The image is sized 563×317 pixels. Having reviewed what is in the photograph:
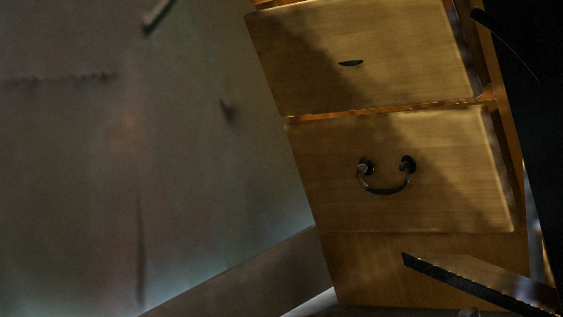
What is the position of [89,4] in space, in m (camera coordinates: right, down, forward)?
(-0.243, -0.194, 1.712)

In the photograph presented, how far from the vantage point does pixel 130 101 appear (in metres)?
1.75

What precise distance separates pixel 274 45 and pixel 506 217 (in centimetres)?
38.2

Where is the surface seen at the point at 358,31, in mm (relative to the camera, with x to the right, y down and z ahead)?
(91, -150, 1593)

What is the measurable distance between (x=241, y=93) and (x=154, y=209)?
0.21m

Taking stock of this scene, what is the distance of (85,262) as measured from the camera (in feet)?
5.56

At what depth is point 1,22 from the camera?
1633 mm

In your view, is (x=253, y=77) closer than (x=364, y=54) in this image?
No

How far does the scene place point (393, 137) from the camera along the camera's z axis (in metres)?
1.63

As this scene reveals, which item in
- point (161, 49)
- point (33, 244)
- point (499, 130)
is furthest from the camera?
point (161, 49)

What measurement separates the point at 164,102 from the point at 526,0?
841 millimetres

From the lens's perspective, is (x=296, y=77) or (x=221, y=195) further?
(x=221, y=195)

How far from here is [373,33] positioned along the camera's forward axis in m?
1.58

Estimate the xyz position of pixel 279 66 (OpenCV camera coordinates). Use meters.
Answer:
(-0.003, -0.117, 1.728)

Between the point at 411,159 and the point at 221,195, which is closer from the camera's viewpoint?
the point at 411,159

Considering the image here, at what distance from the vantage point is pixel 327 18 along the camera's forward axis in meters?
1.62

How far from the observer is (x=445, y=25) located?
4.881 feet

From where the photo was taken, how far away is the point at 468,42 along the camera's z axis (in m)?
1.51

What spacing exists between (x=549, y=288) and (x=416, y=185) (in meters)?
0.41

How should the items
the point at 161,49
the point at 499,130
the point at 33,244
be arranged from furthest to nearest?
the point at 161,49, the point at 33,244, the point at 499,130

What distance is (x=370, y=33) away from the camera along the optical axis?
1.58m

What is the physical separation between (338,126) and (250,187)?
0.22 metres

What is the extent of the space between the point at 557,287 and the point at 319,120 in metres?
0.66
